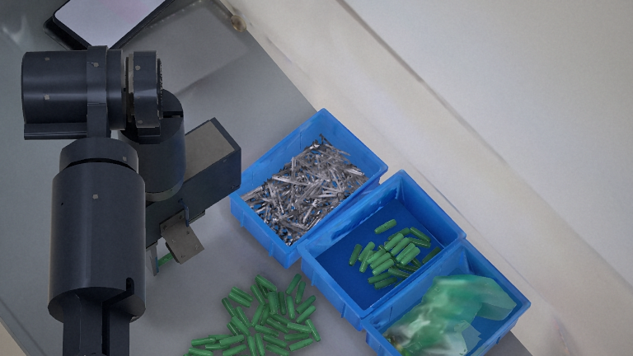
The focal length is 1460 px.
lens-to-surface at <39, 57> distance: 1.16 metres
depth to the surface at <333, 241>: 1.48 metres
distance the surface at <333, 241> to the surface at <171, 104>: 0.31 metres
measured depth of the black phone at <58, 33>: 1.59 metres
